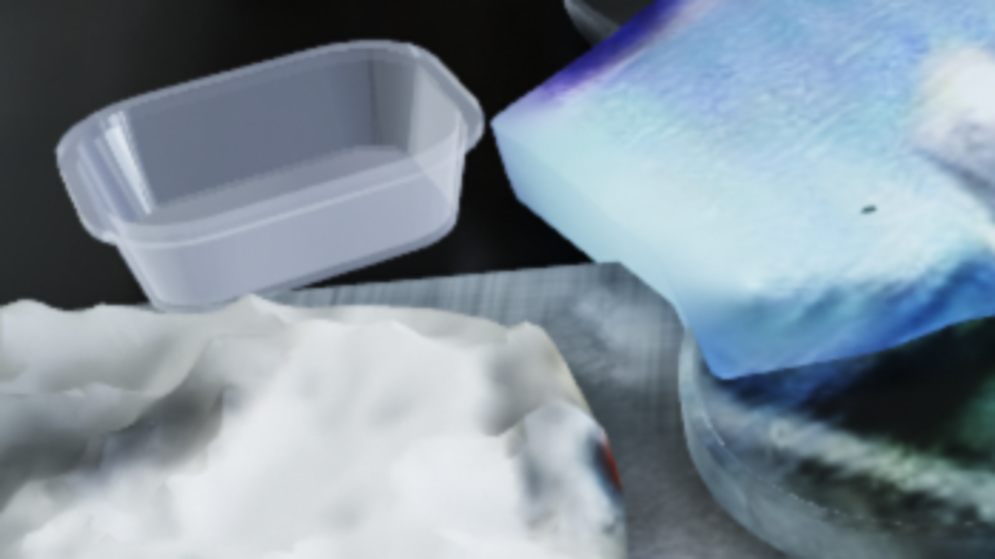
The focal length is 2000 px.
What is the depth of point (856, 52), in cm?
49.2
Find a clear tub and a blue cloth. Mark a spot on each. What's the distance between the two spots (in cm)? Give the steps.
Clear tub: at (272, 223), depth ≈ 45.1 cm
Blue cloth: at (962, 58), depth ≈ 48.3 cm
Offset in the image plane ≈ 16.4 cm
Depth offset = 48.3 − 45.1 = 3.2 cm
Distance = √(offset in the image plane² + depth offset²) = √(16.4² + 3.2²) = 16.7 cm
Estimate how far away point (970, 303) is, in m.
0.41
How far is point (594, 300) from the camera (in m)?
0.45
